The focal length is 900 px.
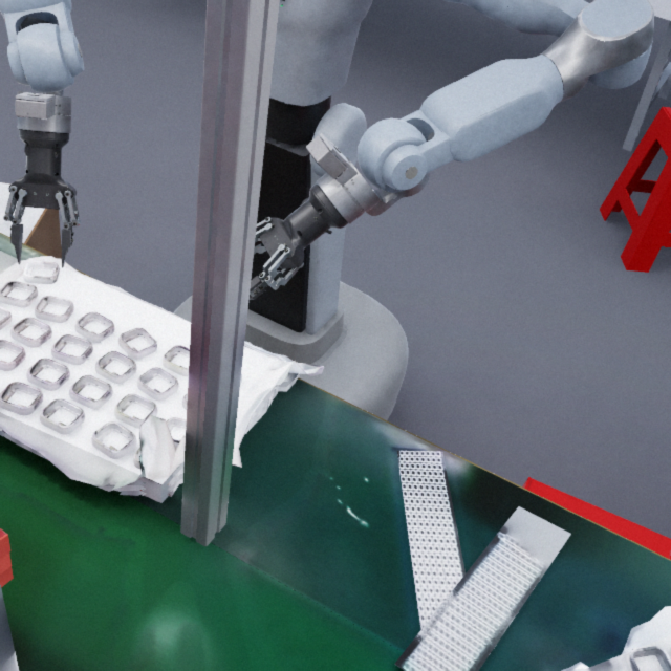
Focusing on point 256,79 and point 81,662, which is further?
point 81,662

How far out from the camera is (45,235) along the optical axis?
6.050 feet

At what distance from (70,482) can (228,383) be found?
13.01 inches

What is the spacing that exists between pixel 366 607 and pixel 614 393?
5.500ft

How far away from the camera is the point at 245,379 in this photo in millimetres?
1250

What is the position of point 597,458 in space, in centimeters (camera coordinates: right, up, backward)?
(67.8, -31.9, -232.6)

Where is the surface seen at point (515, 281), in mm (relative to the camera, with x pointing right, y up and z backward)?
(579, 174, -2887)

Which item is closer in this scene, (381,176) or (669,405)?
(381,176)

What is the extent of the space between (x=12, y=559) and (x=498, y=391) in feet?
5.461

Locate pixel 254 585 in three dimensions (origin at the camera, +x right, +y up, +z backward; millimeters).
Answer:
(-95, -291, -1044)

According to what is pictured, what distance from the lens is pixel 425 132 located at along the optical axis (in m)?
1.236

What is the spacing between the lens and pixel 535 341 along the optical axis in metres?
2.665

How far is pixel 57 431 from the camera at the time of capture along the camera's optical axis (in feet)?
3.697

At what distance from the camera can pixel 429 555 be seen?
110.8cm

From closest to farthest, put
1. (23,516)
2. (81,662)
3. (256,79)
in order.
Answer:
(256,79) < (81,662) < (23,516)

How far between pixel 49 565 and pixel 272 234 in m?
0.516

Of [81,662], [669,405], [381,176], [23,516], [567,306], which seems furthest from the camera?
[567,306]

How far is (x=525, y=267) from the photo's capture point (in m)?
2.955

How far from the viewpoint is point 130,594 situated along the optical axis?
101.3 centimetres

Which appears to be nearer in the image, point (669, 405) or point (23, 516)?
point (23, 516)

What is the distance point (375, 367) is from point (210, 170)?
4.490 feet

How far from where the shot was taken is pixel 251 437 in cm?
121.9

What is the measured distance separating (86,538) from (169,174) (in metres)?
2.203
